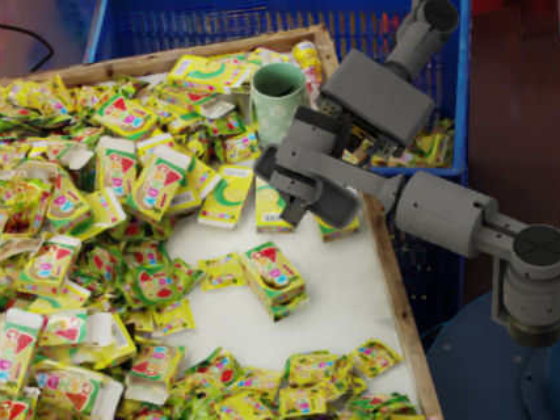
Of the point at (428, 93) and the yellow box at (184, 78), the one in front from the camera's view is the yellow box at (184, 78).
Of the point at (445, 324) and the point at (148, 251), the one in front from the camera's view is the point at (148, 251).
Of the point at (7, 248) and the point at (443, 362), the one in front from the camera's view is the point at (7, 248).
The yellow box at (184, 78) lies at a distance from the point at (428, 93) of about 0.85 m.
